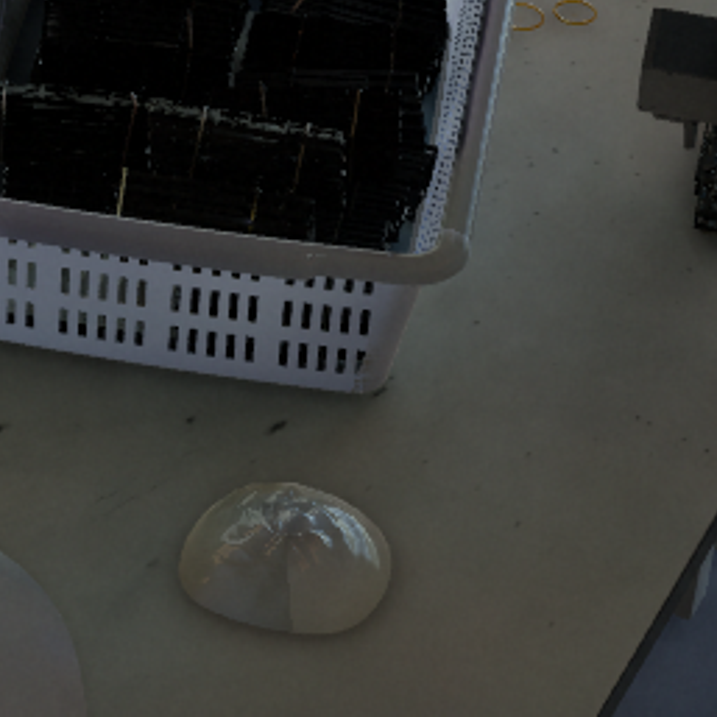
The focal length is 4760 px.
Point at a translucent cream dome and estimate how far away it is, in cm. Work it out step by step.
Position in the image: (308, 564)
Opposite edges: (192, 527), (384, 591)
Size in the image = √((384 - 192)² + (591 - 527)²) = 202 px
Real size ≈ 12.2 cm
Distance from the camera = focal length · real size / size in the image = 4760 · 12.2 / 202 = 287.5 cm
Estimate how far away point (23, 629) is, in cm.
278.3
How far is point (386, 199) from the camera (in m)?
3.057
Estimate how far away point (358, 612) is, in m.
2.816
